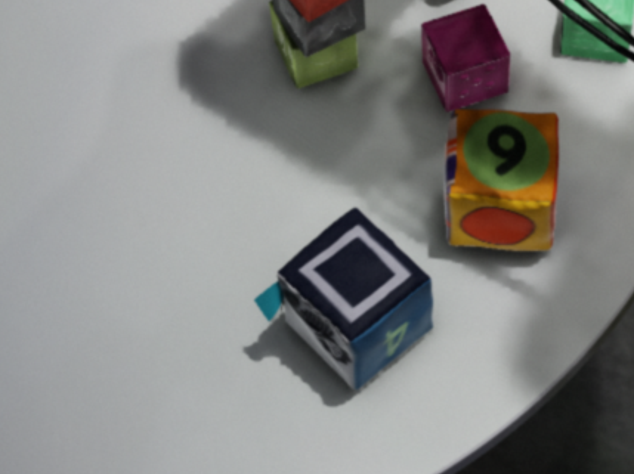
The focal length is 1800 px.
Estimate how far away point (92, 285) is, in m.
1.360
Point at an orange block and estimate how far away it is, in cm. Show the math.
Location: (482, 205)
Endpoints: (496, 247), (504, 109)
Size in the image = √((504 − 496)² + (247 − 109)²) = 138 px
Physical size ≈ 10.3 cm
Depth = focal length × physical size / size in the image = 1800 × 10.3 / 138 = 134.3 cm
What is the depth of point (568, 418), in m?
2.050
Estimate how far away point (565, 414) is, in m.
2.054
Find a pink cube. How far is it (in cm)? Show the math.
Location: (452, 56)
Endpoints: (451, 13), (480, 101)
Size in the image = √((480 − 451)² + (101 − 13)²) = 93 px
Physical size ≈ 7.4 cm
Depth = focal length × physical size / size in the image = 1800 × 7.4 / 93 = 143.2 cm
